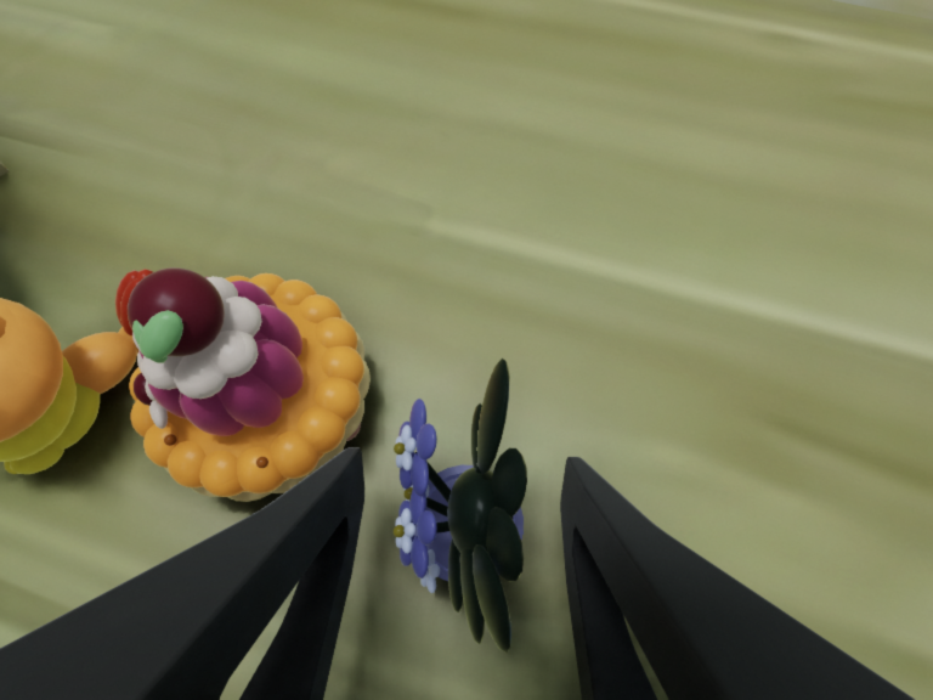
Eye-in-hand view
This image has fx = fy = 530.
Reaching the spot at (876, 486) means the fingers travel 10.8 cm right, 1.9 cm down and 2.0 cm forward.
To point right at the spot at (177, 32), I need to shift 12.0 cm left and 9.1 cm up.
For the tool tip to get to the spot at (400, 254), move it 2.3 cm left, 2.6 cm up and 7.4 cm forward.
